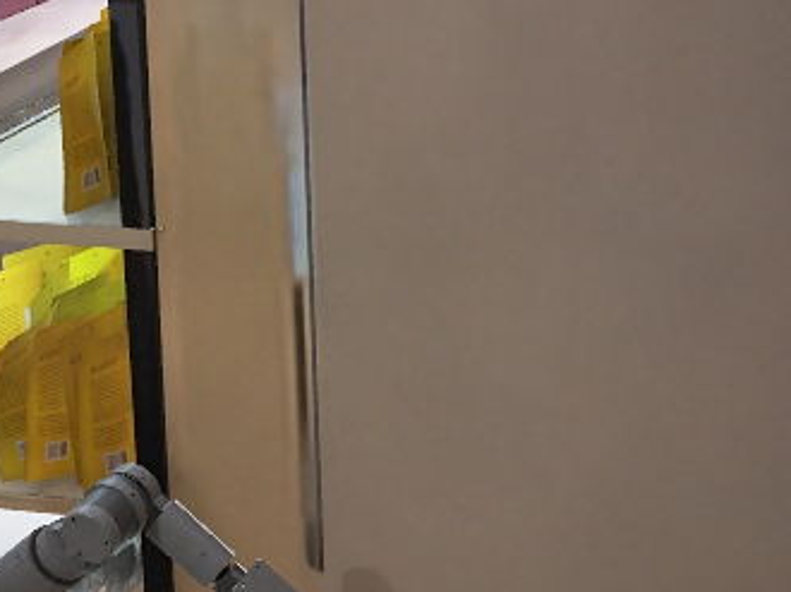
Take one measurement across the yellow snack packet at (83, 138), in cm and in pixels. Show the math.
Actual span ~ 18.6 cm
Opposite edges: (81, 43), (86, 208)
Span in the image = sqrt((86 - 81)**2 + (208 - 43)**2) = 165 px
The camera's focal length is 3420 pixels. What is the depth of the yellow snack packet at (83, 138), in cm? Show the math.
Depth = focal length * actual span / span in the image = 3420 * 18.6 / 165 = 385.5 cm
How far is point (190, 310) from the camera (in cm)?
380.9
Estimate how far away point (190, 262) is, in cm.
379.3
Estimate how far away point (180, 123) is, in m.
3.751
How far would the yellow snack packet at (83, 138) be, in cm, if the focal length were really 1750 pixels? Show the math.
Depth = focal length * actual span / span in the image = 1750 * 18.6 / 165 = 197.3 cm
